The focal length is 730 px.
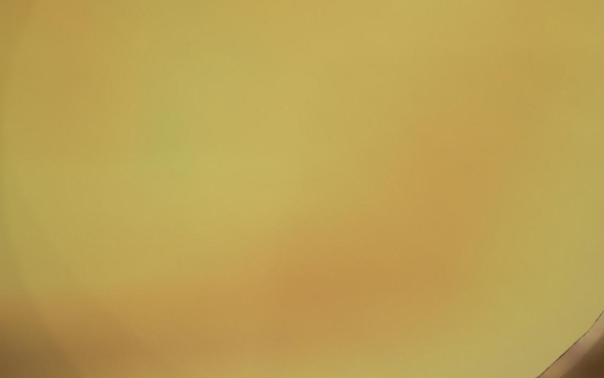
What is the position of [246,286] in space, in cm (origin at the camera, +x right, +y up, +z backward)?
(-0.5, -0.8, -6.0)

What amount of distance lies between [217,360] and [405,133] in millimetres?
27

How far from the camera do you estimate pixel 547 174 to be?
67mm

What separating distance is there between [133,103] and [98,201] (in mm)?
11

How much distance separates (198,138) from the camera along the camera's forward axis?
0.068 meters

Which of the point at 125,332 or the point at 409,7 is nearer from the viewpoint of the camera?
the point at 125,332

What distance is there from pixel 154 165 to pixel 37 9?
24 millimetres

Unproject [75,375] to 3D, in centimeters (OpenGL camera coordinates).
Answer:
(-1.7, -1.4, -5.6)

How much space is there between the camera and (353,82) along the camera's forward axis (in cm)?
7.2

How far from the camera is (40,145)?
0.218 ft

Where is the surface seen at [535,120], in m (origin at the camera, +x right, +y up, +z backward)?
(0.022, 0.007, -0.071)

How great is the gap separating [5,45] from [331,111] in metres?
0.033

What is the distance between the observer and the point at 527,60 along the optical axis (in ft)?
0.245

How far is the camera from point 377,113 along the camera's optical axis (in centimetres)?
7.0

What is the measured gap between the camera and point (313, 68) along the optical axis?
0.238 feet

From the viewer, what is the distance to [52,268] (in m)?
0.060

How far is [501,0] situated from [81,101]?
4.5cm

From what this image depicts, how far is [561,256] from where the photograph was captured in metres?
0.063
